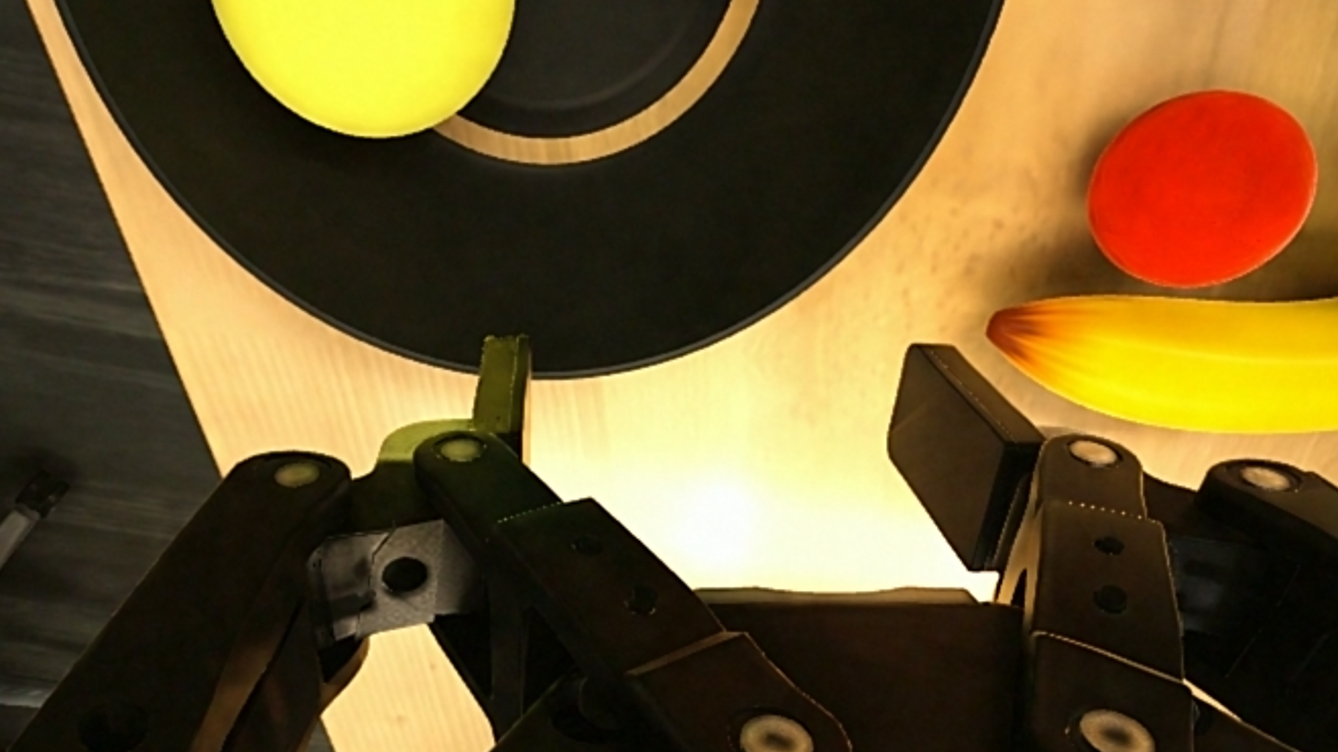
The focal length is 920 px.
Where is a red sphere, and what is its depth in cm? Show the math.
Position in the image: (1149, 200)
Edge pixels: (1202, 91), (1202, 286)
Span in pixels = 286 - 91 = 195 px
Real span ~ 4.4 cm
Distance from the camera = focal length * real span / span in pixels = 920 * 4.4 / 195 = 20.8 cm
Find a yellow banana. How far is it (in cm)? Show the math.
Position in the image: (1330, 344)
Edge pixels: (1180, 299), (1182, 428)
Span in pixels = sqrt((1182 - 1180)**2 + (428 - 299)**2) = 129 px
Real span ~ 3.5 cm
Distance from the camera = focal length * real span / span in pixels = 920 * 3.5 / 129 = 25.0 cm
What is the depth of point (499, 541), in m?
0.09
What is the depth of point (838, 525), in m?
0.30
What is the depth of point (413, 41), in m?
0.17
